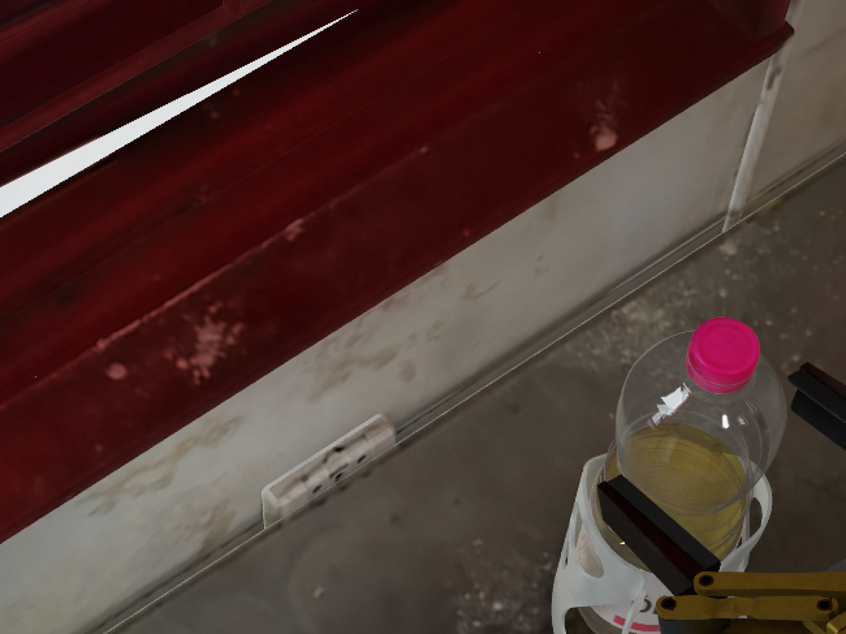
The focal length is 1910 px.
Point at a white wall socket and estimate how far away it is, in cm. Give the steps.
Position in the image: (363, 448)
Edges: (263, 508), (393, 424)
Apparent size = sqrt((393 - 263)^2 + (508 - 424)^2) = 155 px
True size: about 8.4 cm
Distance from the camera = focal length * true size / apparent size = 1910 * 8.4 / 155 = 103.5 cm
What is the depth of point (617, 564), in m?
0.86
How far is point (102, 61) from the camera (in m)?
0.88
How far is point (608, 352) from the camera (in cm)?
107.4
